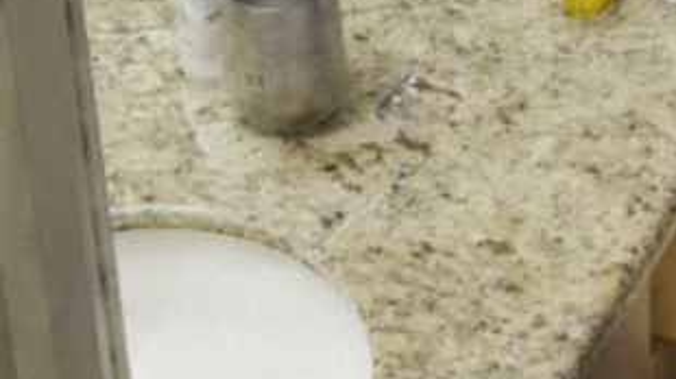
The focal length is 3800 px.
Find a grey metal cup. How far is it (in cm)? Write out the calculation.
Pixel: (299, 11)
Edges: (222, 40), (344, 33)
Size in pixels = √((344 - 222)² + (40 - 33)²) = 122 px
Actual size ≈ 8.3 cm
Depth = focal length × actual size / size in pixels = 3800 × 8.3 / 122 = 258.5 cm
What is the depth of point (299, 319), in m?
2.575
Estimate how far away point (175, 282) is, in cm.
261.4
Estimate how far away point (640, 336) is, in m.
2.685
